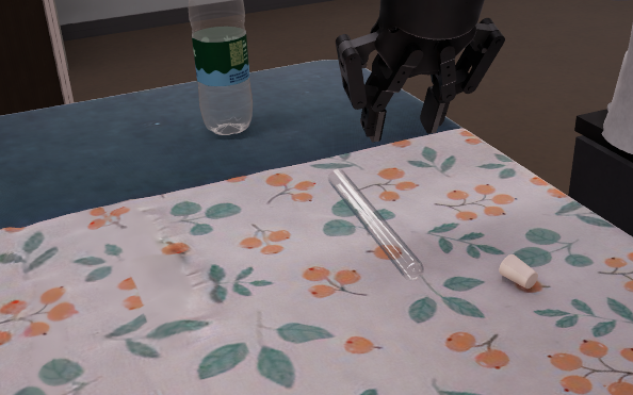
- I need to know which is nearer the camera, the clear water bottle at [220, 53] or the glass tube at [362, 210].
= glass tube
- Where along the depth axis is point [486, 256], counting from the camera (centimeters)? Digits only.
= 69.3
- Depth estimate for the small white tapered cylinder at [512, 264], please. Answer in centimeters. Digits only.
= 64.6
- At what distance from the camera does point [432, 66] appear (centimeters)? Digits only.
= 61.1
